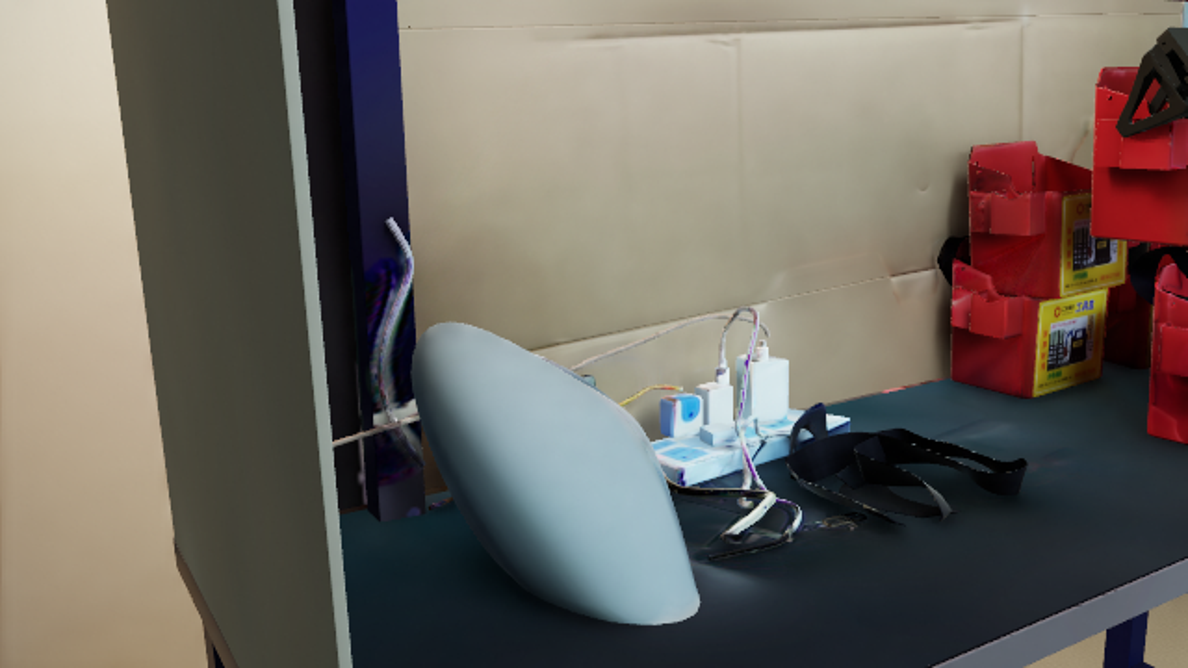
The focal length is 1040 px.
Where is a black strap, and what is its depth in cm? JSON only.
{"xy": [884, 457], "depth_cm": 93.9}
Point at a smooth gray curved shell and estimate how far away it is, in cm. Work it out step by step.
Pixel: (526, 474)
Endpoints: (480, 328), (627, 623)
Size in the image = √((627 - 480)² + (623 - 328)²) = 330 px
Physical size ≈ 23.9 cm
Distance from the camera = focal length × physical size / size in the image = 1040 × 23.9 / 330 = 75.3 cm
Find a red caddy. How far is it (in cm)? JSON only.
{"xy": [1007, 333], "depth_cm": 113.4}
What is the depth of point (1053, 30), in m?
1.255
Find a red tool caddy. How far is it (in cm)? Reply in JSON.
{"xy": [1020, 249], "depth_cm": 113.6}
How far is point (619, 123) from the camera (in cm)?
97.6
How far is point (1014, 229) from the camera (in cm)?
110.7
